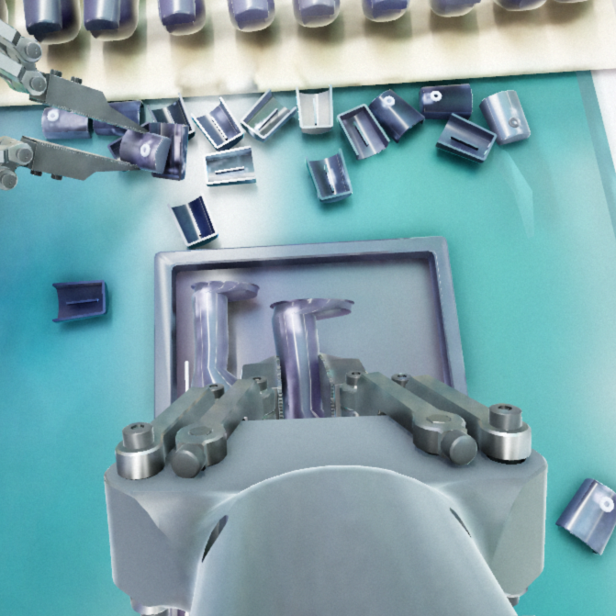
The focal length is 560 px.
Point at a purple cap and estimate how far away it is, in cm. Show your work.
Position in the image: (156, 145)
Endpoints: (139, 167), (148, 132)
Span in pixels = √((148 − 139)² + (167 − 132)²) = 36 px
Physical span ≈ 1.9 cm
Depth = focal length × physical span / span in pixels = 560 × 1.9 / 36 = 29.6 cm
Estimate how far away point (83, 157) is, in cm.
26.9
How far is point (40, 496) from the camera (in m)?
0.277
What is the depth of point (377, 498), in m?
0.082
